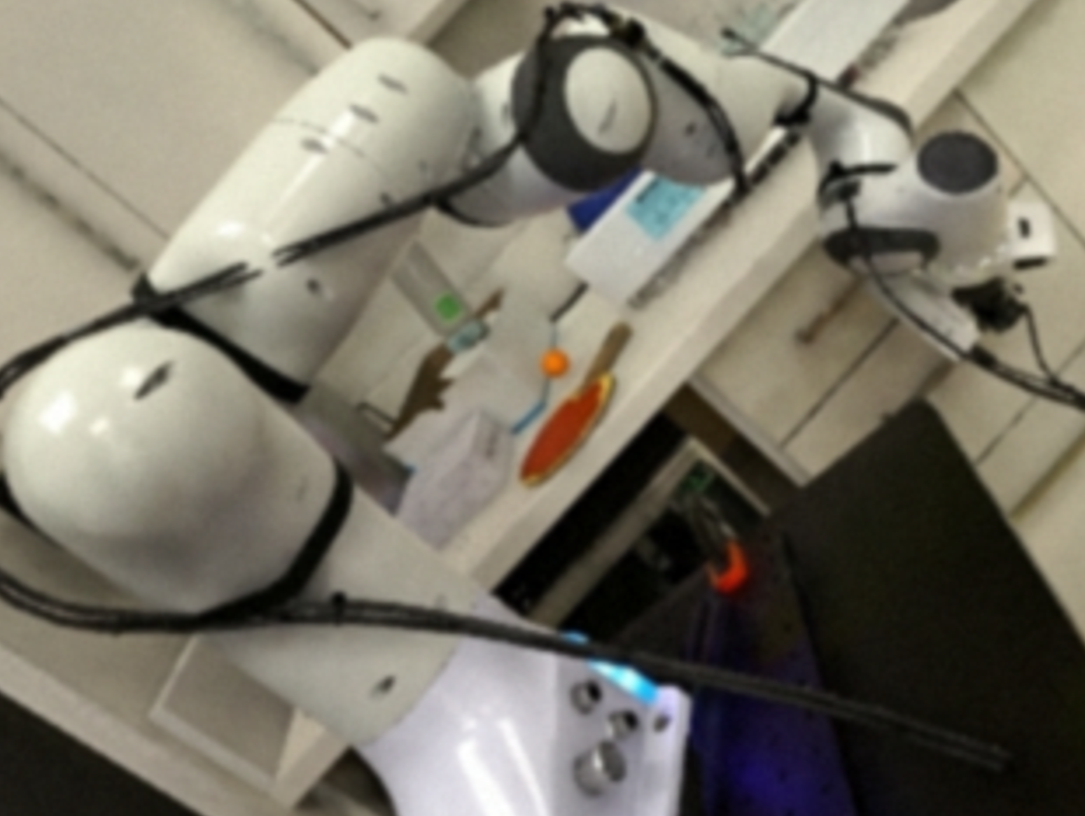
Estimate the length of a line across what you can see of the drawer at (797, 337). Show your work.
True size ≈ 14.6 cm
Endpoints: (758, 301), (841, 378)
Apparent size = √((841 − 758)² + (378 − 301)²) = 113 px
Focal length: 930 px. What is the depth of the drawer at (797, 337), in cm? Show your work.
Depth = focal length × true size / apparent size = 930 × 14.6 / 113 = 120.2 cm
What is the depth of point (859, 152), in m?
0.899
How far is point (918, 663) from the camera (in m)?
0.511
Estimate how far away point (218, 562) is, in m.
0.435
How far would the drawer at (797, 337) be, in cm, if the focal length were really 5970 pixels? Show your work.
Depth = focal length × true size / apparent size = 5970 × 14.6 / 113 = 771.3 cm
